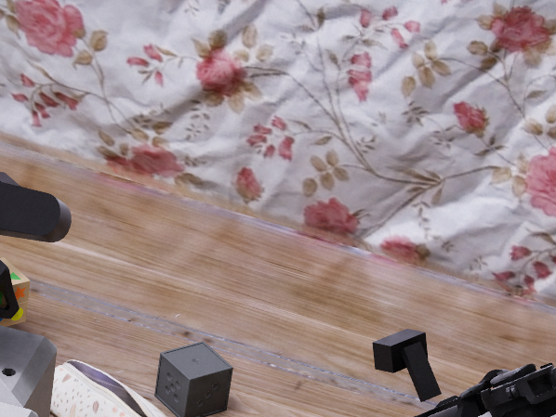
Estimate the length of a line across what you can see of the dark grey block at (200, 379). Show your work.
True size ~ 8.6 cm
Edge pixels: (154, 392), (232, 371)
Apparent size = sqrt((232 - 154)**2 + (392 - 371)**2) = 81 px
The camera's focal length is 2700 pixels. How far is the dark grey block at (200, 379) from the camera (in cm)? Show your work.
Distance from the camera = focal length * true size / apparent size = 2700 * 8.6 / 81 = 286.7 cm
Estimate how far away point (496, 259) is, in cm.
300.1
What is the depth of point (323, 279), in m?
2.978
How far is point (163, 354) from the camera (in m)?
2.703
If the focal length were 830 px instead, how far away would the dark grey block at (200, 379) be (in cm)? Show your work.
Distance from the camera = focal length * true size / apparent size = 830 * 8.6 / 81 = 88.1 cm
